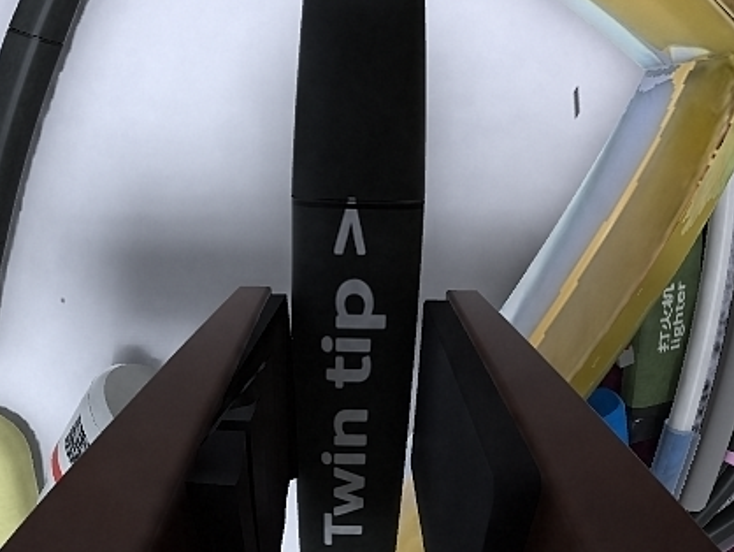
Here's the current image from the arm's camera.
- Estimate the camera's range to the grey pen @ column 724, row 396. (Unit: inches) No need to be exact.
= 5
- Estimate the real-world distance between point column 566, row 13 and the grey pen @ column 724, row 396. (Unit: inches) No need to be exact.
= 5
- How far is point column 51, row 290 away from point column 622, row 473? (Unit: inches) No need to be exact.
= 6
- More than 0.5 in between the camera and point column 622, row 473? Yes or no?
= Yes.
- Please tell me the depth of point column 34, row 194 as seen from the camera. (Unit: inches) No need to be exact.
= 5
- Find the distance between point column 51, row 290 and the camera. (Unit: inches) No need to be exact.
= 5
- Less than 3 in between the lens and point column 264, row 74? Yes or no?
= No.
